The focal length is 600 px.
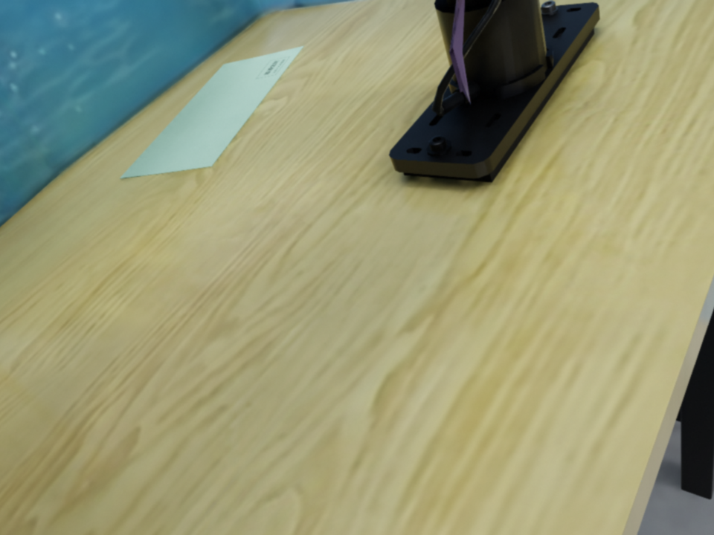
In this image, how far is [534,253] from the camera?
0.998ft

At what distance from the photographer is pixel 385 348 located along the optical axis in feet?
0.954

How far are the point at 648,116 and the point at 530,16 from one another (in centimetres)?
9.1

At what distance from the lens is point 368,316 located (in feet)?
1.020

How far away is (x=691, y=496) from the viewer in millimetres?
890

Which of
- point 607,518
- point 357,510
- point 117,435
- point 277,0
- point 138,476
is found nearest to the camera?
point 607,518

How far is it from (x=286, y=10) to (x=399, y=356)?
0.620 m

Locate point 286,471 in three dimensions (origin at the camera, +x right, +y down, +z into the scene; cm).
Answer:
(-3.0, 8.8, 25.9)

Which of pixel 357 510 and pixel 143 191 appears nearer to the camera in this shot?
pixel 357 510

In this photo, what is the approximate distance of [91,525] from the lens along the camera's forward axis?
0.273m

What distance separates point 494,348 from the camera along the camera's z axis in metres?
0.269

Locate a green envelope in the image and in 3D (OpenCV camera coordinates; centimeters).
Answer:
(236,93), at (-12.3, -17.7, 61.1)

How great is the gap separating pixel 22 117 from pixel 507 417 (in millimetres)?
545

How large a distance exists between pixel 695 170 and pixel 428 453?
0.201m

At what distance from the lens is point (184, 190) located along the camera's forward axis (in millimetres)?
491

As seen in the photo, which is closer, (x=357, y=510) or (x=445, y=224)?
(x=357, y=510)

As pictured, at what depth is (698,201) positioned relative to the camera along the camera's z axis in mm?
292

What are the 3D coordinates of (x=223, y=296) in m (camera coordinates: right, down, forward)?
(-0.082, 0.017, 0.367)
